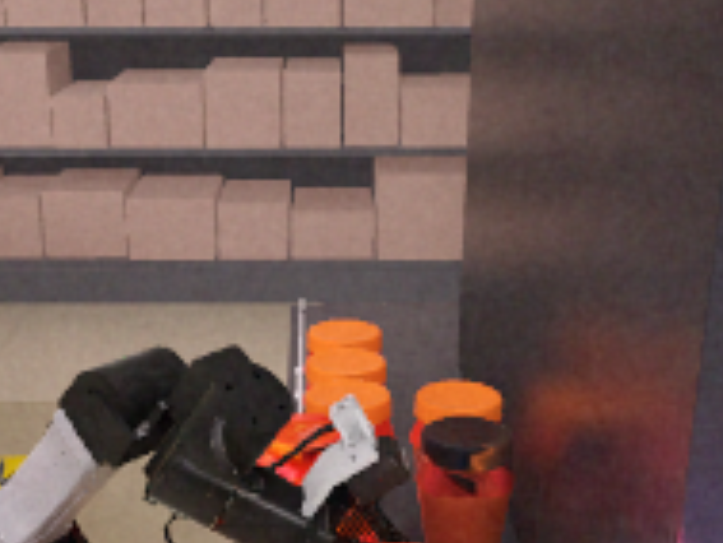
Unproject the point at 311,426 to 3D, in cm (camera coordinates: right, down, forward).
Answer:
(-4.7, 14.6, 109.3)

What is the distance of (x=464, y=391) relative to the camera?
118.1 centimetres

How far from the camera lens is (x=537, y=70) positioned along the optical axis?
3.543 ft

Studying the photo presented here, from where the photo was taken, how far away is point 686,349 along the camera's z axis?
646mm

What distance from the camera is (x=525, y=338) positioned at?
1.122m

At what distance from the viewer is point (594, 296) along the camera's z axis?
0.854 metres

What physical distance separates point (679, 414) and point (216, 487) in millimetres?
313

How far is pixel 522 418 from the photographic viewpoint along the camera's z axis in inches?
44.81

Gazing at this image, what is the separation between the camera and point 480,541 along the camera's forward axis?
3.512 feet

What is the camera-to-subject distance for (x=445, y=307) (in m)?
1.890

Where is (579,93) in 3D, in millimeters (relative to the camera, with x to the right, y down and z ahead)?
(165, -133, 912)

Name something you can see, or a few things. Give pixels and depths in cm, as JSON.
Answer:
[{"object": "relish jar", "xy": [464, 521], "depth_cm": 106.0}]

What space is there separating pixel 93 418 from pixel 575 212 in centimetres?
39.7
